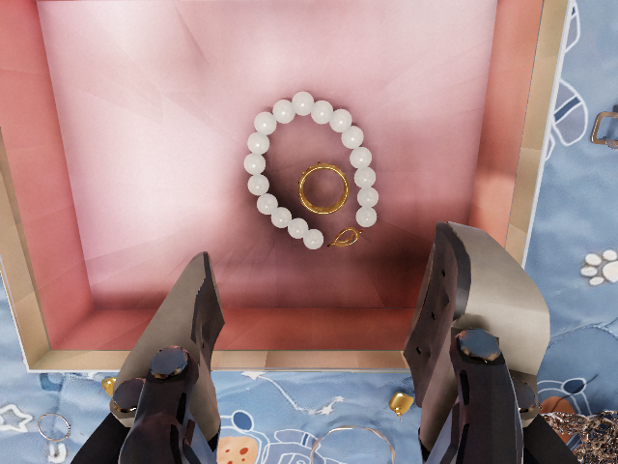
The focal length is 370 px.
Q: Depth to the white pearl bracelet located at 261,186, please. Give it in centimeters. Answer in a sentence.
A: It's about 17 centimeters away.
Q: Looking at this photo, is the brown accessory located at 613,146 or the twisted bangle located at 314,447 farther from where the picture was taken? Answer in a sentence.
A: The twisted bangle is further away.
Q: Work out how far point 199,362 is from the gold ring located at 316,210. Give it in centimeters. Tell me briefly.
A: Estimated: 10 centimeters.
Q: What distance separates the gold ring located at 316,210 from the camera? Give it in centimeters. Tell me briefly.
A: Close to 17 centimeters.
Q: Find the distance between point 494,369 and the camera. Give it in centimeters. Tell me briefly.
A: 7 centimeters or so.
